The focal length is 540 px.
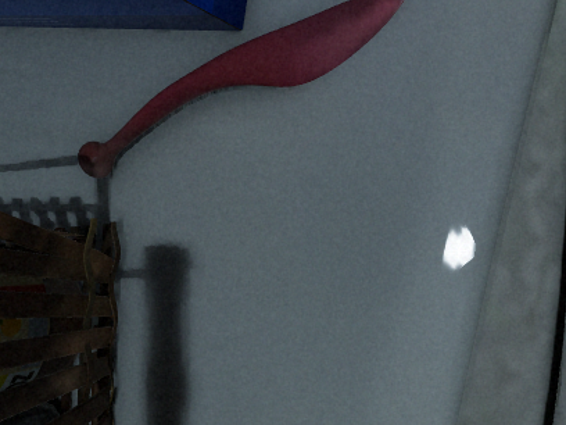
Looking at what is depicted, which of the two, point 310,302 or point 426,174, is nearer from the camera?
point 426,174

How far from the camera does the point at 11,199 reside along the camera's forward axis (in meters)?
0.32

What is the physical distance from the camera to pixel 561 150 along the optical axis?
0.19 metres

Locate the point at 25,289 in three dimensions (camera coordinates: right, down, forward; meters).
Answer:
(-0.116, 0.034, 0.247)

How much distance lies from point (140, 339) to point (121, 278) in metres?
0.03

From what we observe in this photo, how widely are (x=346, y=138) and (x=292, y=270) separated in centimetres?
5.6

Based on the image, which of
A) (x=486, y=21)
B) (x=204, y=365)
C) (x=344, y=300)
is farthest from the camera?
(x=204, y=365)

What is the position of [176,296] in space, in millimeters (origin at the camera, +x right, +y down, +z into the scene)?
(-48, 37, 246)

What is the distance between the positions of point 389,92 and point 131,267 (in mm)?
149

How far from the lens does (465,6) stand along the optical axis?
18.4 centimetres

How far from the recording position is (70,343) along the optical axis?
225mm

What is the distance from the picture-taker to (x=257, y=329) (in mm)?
223

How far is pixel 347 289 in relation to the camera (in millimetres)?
202

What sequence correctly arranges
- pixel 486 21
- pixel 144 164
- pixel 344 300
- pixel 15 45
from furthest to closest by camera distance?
1. pixel 15 45
2. pixel 144 164
3. pixel 344 300
4. pixel 486 21

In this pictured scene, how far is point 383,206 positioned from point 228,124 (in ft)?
0.27

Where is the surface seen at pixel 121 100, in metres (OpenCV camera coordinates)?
(-0.084, -0.058, 0.274)

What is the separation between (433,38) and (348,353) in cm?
11.9

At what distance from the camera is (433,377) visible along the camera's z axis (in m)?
0.19

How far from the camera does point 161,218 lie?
0.833ft

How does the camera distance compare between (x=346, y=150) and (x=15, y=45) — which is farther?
(x=15, y=45)

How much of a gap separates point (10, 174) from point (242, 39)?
0.580 ft

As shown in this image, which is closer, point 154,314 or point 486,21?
point 486,21

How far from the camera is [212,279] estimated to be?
23.6cm
